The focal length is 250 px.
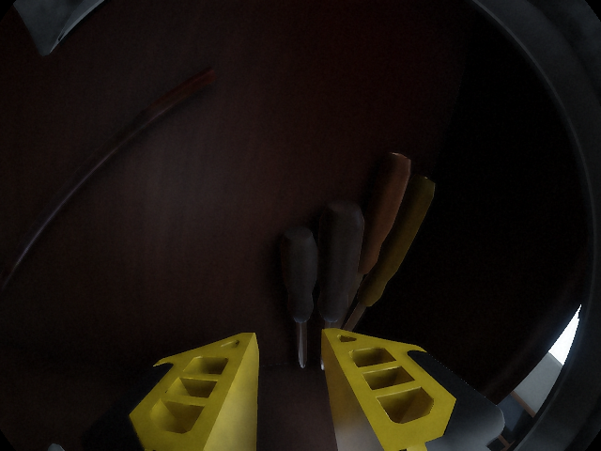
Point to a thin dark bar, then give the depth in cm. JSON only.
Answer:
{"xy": [99, 155], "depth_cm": 6.1}

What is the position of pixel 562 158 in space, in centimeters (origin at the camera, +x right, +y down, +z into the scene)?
(11.8, -3.0, 6.5)

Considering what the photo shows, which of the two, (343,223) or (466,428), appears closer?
(466,428)

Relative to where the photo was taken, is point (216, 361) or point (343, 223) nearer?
point (216, 361)

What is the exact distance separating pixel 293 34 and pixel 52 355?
212mm

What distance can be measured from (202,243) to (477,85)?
0.169 metres

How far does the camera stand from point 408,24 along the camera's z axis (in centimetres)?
8.6

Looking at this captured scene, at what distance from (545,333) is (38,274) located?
22.9 centimetres

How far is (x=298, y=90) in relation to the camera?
0.085m

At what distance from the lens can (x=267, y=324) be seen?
0.135 meters

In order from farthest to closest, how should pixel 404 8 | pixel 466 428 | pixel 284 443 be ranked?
pixel 284 443, pixel 404 8, pixel 466 428

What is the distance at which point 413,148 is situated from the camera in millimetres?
120

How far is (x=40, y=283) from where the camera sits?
0.069 m

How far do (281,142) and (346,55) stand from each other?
0.046 m

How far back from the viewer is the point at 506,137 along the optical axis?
9.2cm

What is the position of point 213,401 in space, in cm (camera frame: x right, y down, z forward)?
(-1.9, 3.9, 4.3)

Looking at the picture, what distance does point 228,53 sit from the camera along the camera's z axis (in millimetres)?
69

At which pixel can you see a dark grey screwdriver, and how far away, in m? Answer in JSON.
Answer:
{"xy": [303, 272], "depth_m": 0.105}

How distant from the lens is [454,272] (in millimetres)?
116
